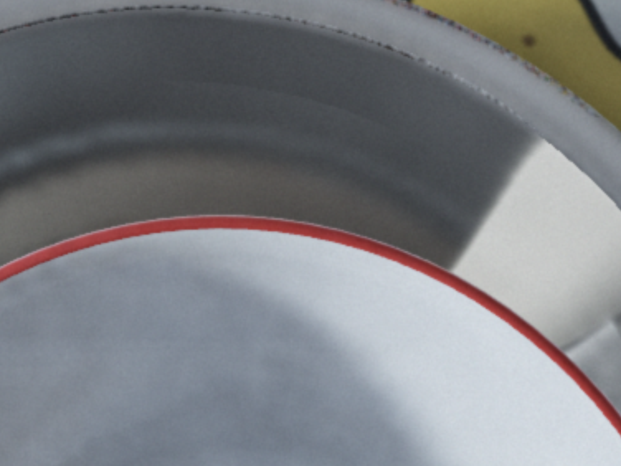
<question>What is the true 3D distance from the spot at (241, 372) to the spot at (506, 184) (metres)? Answer in JSON.</question>
<answer>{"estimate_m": 0.044}</answer>
<question>Which is closer to the camera if you compare the spot at (265, 210) and the spot at (268, 408)? Answer in JSON.</question>
<answer>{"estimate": "spot at (268, 408)"}</answer>
<question>How far is the spot at (268, 408) away from the spot at (535, 235) (metres)? Answer in JSON.</question>
<answer>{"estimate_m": 0.042}</answer>
<question>Can you estimate how far the spot at (53, 159) is from the spot at (410, 242) (metres)? Answer in JSON.</question>
<answer>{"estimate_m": 0.048}</answer>
<question>camera to the spot at (241, 372) distance pls
Use metres. Answer in JSON.</question>
<answer>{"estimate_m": 0.129}</answer>
<question>Estimate the camera's range to the spot at (535, 235). Use metres. Answer in JSON.</question>
<answer>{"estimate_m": 0.151}</answer>
<question>Please report the distance between the lens and the spot at (506, 184). Use metres. Answer in JSON.</question>
<answer>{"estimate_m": 0.151}</answer>
